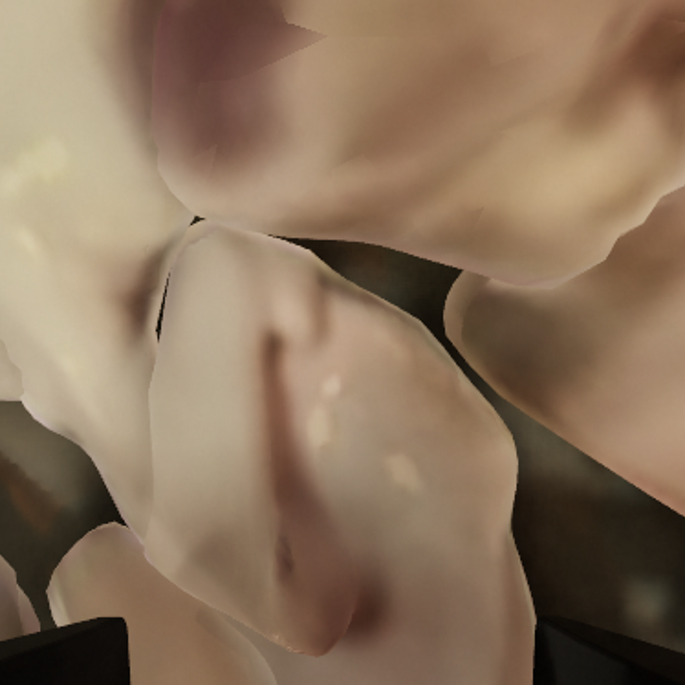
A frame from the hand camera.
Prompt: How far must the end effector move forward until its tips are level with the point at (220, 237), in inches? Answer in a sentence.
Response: The gripper's remaining advance to be level with the point at (220, 237) is 0.7 inches.

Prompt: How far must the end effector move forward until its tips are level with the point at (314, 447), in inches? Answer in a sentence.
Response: The gripper's remaining advance to be level with the point at (314, 447) is 0.4 inches.

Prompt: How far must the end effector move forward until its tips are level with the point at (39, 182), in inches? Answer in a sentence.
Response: The gripper's remaining advance to be level with the point at (39, 182) is 0.5 inches.

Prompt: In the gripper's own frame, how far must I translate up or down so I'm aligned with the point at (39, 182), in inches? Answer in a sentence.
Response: The up/down move of the end effector in its own frame that lines it up with the point at (39, 182) is 2.1 inches up.

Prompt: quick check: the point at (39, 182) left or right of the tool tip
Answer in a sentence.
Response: Relative to my fingers, the point at (39, 182) is on my left.

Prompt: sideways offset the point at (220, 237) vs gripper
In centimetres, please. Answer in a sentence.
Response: Lining my fingers up with the point at (220, 237) takes a sideways move of 1.4 centimetres left.

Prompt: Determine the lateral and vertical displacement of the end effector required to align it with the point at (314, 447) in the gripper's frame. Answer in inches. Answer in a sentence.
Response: To line the gripper up with the point at (314, 447) in its own frame, it should move 0.1 inches left and 0.9 inches up.

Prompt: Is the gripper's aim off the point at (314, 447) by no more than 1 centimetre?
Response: no

